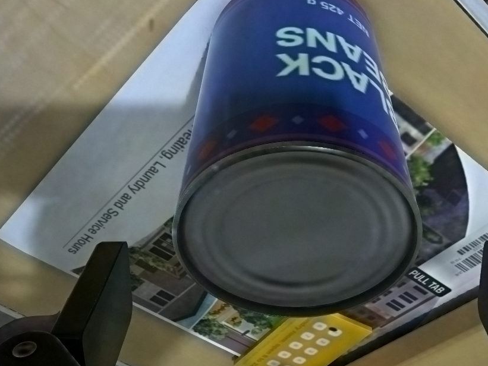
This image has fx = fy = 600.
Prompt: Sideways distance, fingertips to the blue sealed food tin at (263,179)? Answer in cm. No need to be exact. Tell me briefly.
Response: Around 1 cm to the left.

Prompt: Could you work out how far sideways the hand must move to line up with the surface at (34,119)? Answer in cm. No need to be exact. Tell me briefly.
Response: Maybe 13 cm to the left.

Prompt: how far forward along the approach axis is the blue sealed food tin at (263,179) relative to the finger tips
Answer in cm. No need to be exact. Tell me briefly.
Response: 1 cm ahead.

